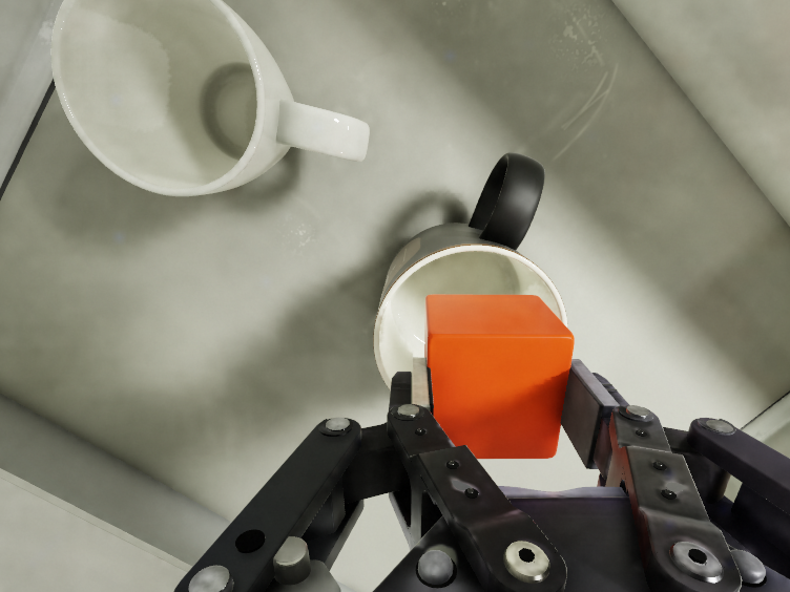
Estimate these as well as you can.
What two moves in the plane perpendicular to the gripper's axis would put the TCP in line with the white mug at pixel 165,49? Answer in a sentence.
To face the white mug at pixel 165,49 head-on, the hand should translate 13.6cm left and 12.0cm up.
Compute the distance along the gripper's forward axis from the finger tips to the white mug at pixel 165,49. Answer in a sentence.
In the gripper's forward direction, the gap from the tips to the white mug at pixel 165,49 measures 8.2cm.
